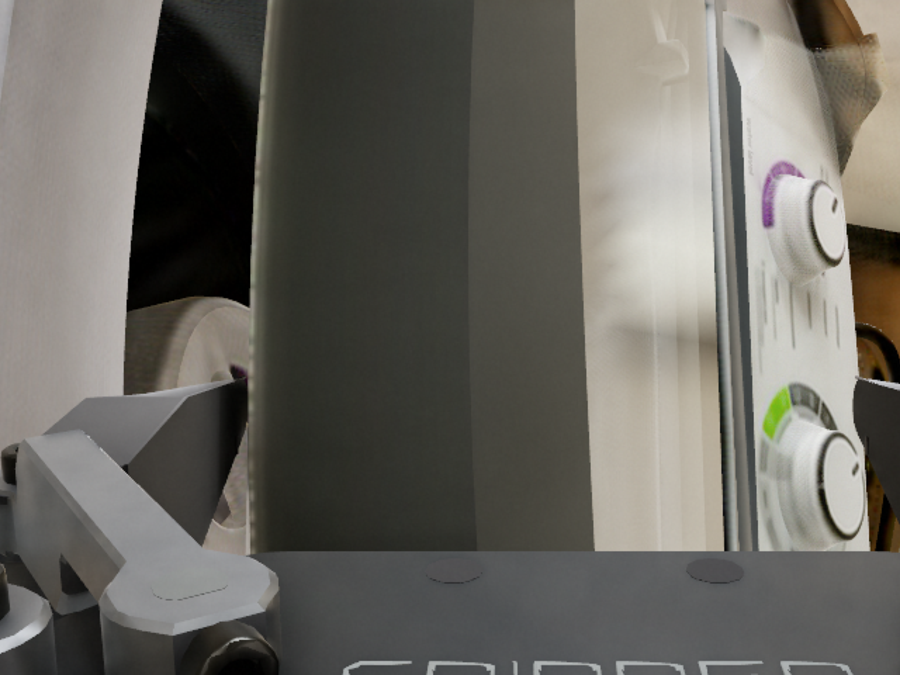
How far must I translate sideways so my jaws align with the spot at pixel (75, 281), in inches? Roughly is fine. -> left: 3 inches
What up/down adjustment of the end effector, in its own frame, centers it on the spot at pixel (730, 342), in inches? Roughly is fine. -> down: 3 inches
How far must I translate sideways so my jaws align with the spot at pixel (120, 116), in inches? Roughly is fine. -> left: 3 inches
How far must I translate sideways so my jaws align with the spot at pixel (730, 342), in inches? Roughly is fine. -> right: 3 inches
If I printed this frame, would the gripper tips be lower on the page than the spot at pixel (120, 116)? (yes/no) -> yes
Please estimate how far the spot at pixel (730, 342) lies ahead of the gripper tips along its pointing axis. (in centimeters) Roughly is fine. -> approximately 31 centimeters
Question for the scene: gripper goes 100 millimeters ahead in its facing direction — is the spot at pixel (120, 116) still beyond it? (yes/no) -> no
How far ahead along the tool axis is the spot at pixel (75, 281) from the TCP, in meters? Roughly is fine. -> approximately 0.03 meters
